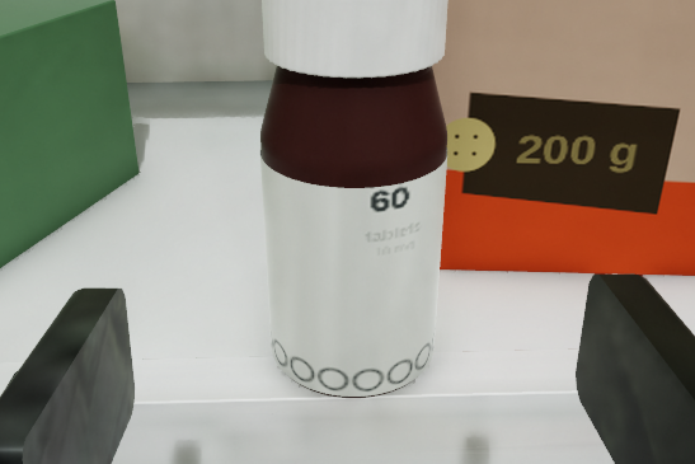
<question>How far forward is the small bottle seen at (348,223), measured from the fingertips along where the gripper points in mm?</question>
<answer>56 millimeters</answer>
<question>How far forward is the spot at pixel (221,284), measured from the fingertips along where the gripper points in mm?</question>
<answer>121 millimeters</answer>
<question>How far forward is the spot at pixel (688,209), measured from the fingertips along where the gripper points in mm?</question>
<answer>120 millimeters</answer>
<question>How far forward is the spot at pixel (560,310), measured from the fingertips along where the gripper points in mm?</question>
<answer>104 millimeters</answer>
<question>What's the horizontal offset of the spot at pixel (688,209) from the tool tip in this view in mm?</question>
<answer>116 millimeters to the right</answer>
